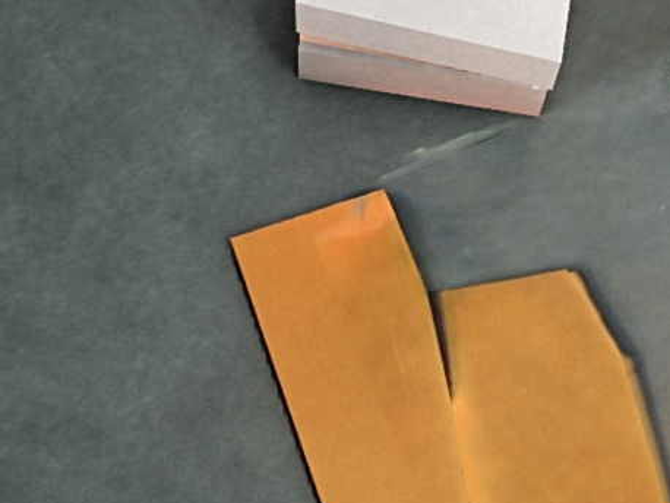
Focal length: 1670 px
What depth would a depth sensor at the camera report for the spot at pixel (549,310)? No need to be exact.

The camera is 5 ft from the spot at pixel (549,310).

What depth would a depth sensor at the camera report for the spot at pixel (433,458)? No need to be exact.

The camera is 4 ft from the spot at pixel (433,458).

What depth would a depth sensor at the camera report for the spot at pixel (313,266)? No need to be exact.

The camera is 5 ft from the spot at pixel (313,266).

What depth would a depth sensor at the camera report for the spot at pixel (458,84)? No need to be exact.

The camera is 5 ft from the spot at pixel (458,84).

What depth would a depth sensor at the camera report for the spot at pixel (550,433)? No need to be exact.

The camera is 4 ft from the spot at pixel (550,433).

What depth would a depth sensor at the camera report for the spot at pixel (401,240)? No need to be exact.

The camera is 5 ft from the spot at pixel (401,240).

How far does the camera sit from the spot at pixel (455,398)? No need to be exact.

Its depth is about 5 ft.

